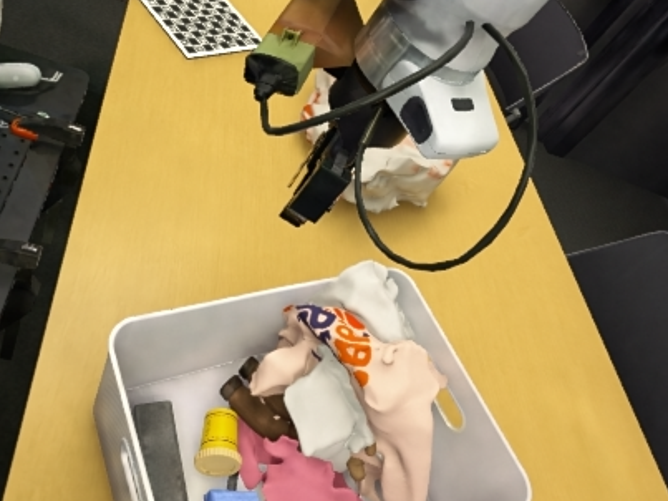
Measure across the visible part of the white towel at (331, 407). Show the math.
Real size ≈ 7.4 cm
Endpoints: (295, 423), (355, 398)
Size in the image = √((355 - 295)² + (423 - 398)²) = 65 px
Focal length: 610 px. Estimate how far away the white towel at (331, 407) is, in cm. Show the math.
Distance = focal length · real size / size in the image = 610 · 7.4 / 65 = 69.4 cm
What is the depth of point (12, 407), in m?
1.553
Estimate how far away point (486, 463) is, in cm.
68.1
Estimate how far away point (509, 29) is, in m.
0.390
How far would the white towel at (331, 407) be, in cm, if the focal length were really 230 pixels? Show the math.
Distance = focal length · real size / size in the image = 230 · 7.4 / 65 = 26.2 cm
